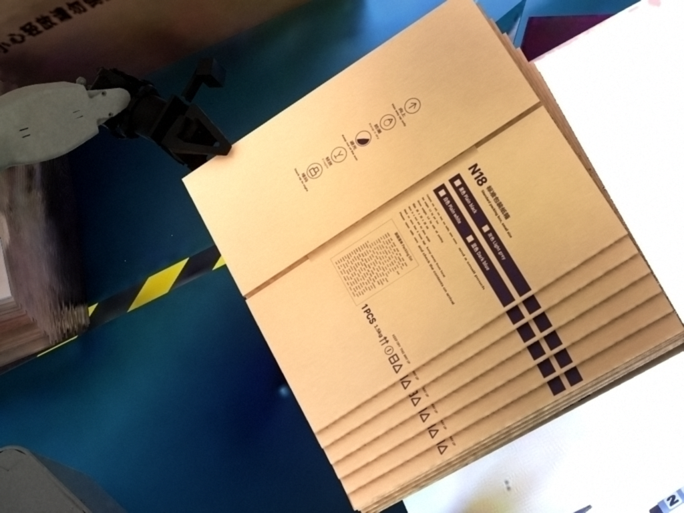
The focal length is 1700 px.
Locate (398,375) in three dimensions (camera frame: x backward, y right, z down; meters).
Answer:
(-2.013, 0.067, 0.141)

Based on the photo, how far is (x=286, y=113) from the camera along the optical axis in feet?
7.165

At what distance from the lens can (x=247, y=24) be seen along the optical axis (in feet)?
9.413

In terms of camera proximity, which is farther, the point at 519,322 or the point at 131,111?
the point at 131,111

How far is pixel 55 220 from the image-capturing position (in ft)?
9.212

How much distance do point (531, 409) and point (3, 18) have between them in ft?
3.835

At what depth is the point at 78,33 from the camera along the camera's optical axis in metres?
2.773

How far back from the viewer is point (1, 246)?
2649 millimetres

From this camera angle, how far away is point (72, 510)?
2417 mm

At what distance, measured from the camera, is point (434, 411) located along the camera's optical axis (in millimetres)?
2002

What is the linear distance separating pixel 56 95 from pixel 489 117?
57.4cm

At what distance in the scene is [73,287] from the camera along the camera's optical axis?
2.788m

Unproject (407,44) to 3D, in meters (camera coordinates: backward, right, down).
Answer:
(-2.154, 0.083, -0.269)

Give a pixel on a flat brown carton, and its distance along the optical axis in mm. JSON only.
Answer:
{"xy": [384, 306], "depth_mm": 2048}

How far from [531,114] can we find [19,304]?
95.6 cm

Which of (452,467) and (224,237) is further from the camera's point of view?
(224,237)

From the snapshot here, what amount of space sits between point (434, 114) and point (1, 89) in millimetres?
971
